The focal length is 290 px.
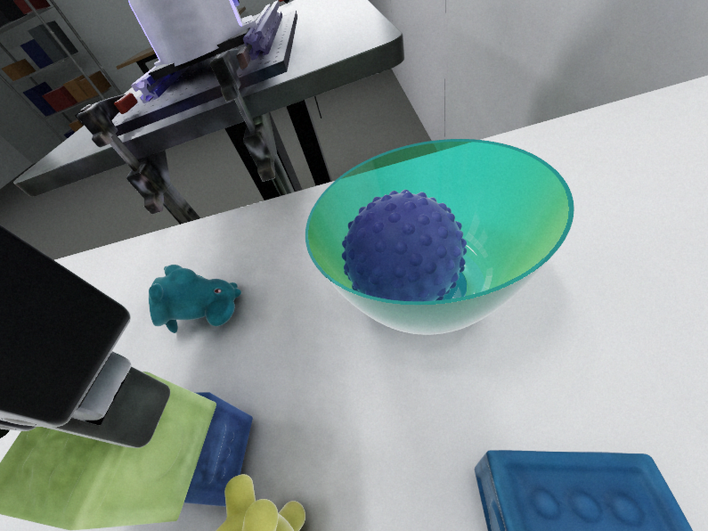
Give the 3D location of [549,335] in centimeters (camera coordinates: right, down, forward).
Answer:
(12.7, 4.9, 20.0)

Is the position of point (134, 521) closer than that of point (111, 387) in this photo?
No

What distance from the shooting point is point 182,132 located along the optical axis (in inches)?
15.25

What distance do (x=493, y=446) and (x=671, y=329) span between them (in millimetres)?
131

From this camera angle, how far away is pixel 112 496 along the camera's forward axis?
0.301ft

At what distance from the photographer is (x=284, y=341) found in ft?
0.782

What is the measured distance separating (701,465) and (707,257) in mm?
142

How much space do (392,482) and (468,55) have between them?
1.320 m

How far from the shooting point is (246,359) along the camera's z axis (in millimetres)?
234

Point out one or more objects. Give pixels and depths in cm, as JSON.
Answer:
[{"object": "teal toy", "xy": [177, 295], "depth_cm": 24.3}, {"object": "purple ball", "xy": [417, 230], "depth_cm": 17.6}]

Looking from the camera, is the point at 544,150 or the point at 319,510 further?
the point at 544,150

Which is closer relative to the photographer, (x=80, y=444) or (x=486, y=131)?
(x=80, y=444)

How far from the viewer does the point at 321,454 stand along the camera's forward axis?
0.173 m

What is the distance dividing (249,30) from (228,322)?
452mm

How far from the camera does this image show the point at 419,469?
0.160 metres

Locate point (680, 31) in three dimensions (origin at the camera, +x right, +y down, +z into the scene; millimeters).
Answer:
(407, -289, 431)

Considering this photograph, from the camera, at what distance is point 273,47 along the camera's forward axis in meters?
0.467

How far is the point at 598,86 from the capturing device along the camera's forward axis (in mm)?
574
